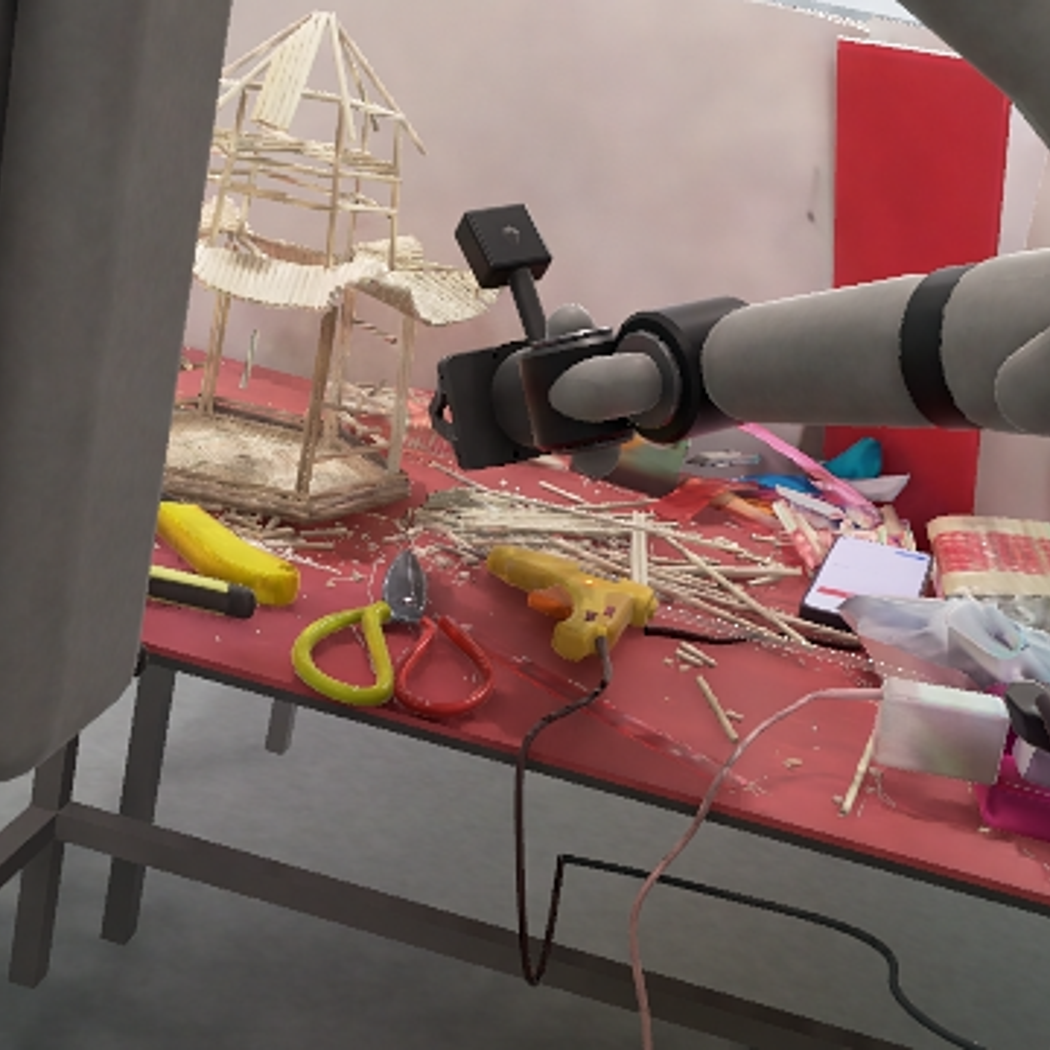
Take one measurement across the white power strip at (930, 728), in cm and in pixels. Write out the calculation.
Physical span ~ 6.4 cm
Edges: (875, 718), (1006, 743)
Apparent span = sqrt((1006 - 875)**2 + (743 - 718)**2) = 133 px
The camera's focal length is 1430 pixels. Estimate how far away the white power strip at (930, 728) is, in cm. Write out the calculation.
Distance from the camera = focal length * physical span / apparent span = 1430 * 6.4 / 133 = 68.8 cm
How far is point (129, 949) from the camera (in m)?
1.623
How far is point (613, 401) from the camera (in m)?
0.662
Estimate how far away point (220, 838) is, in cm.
188.0
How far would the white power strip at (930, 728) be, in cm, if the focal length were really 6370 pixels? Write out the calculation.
Distance from the camera = focal length * physical span / apparent span = 6370 * 6.4 / 133 = 306.5 cm
